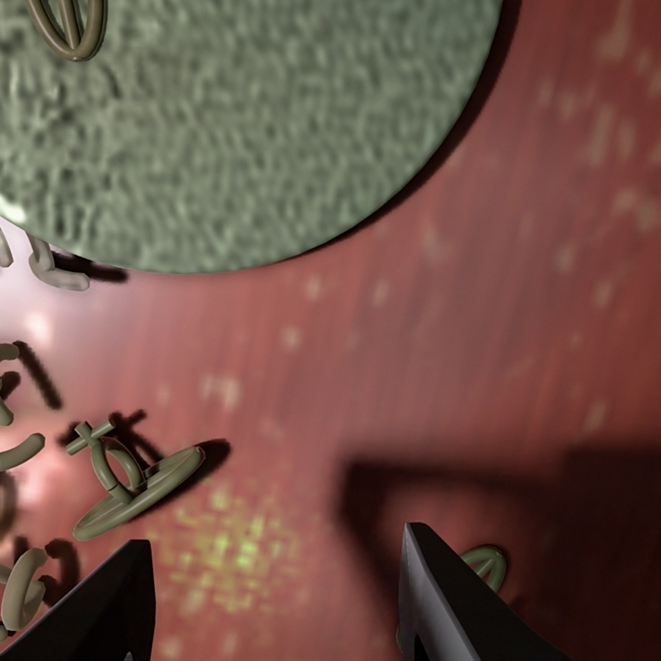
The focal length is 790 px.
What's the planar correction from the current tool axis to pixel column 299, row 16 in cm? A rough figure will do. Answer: right by 0 centimeters; up by 7 centimeters
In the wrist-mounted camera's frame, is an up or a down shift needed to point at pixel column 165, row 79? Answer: up
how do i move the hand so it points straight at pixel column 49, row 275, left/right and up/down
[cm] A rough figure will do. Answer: left by 4 centimeters; up by 3 centimeters
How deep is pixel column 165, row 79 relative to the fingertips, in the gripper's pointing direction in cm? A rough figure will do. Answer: ~5 centimeters
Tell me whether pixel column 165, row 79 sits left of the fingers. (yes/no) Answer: yes
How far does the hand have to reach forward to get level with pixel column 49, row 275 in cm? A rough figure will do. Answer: ~5 centimeters
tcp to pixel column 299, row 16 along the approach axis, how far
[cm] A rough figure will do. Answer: ~6 centimeters
